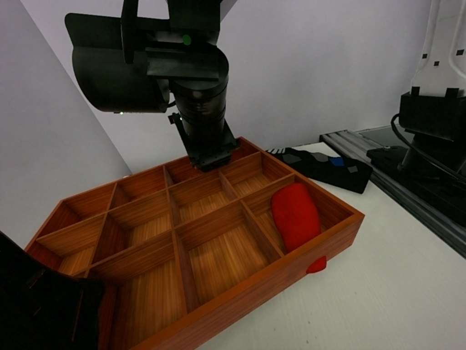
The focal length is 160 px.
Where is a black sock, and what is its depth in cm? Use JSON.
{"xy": [337, 171], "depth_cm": 35.7}
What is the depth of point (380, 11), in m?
0.387
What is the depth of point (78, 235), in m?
0.221
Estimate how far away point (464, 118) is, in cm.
19.3
